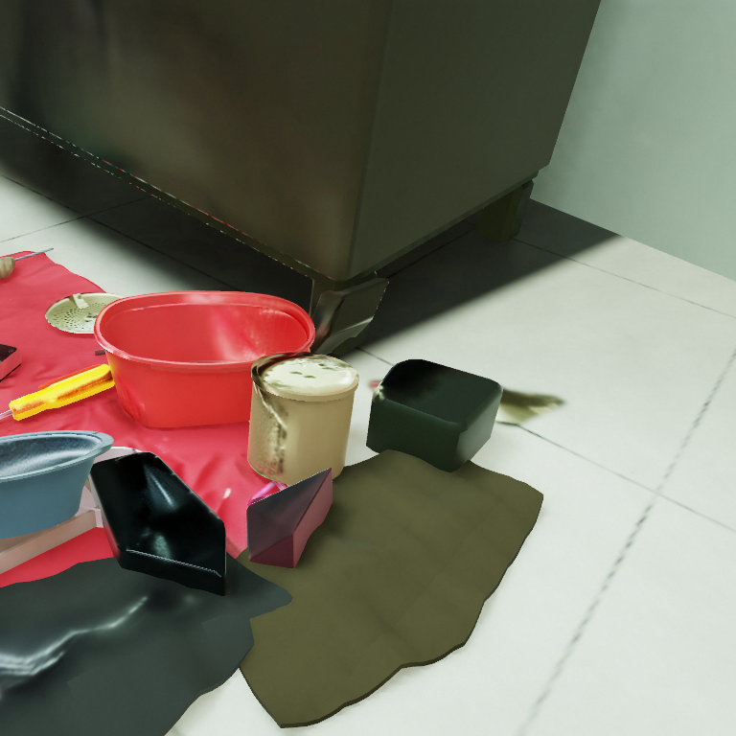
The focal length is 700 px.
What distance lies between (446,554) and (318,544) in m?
0.096

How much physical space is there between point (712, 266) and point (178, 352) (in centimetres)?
76.4

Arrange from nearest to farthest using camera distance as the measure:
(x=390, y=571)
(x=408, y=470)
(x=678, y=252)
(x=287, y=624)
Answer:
1. (x=287, y=624)
2. (x=390, y=571)
3. (x=408, y=470)
4. (x=678, y=252)

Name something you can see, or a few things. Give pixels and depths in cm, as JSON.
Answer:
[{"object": "red plastic tub", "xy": [163, 339], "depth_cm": 67.6}, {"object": "beige paint tin", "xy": [304, 447], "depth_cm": 55.3}]

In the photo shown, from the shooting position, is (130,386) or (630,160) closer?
(130,386)

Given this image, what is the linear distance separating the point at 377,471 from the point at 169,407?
7.39 inches

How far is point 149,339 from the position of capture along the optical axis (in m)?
0.668

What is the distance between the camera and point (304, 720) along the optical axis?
41.3cm

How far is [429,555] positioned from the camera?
52.0cm

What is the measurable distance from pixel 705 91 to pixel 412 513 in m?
0.747

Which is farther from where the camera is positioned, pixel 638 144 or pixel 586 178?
pixel 586 178

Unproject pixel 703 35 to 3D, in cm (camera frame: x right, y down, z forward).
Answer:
(43.8, -43.3, 91.6)

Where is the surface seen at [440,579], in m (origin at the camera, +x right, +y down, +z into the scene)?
(0.052, 0.152, 0.505)

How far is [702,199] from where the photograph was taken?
3.238 feet

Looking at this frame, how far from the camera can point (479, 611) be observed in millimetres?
485

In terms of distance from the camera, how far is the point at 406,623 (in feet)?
1.554

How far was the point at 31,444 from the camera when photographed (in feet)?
1.782

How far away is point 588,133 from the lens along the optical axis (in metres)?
1.075
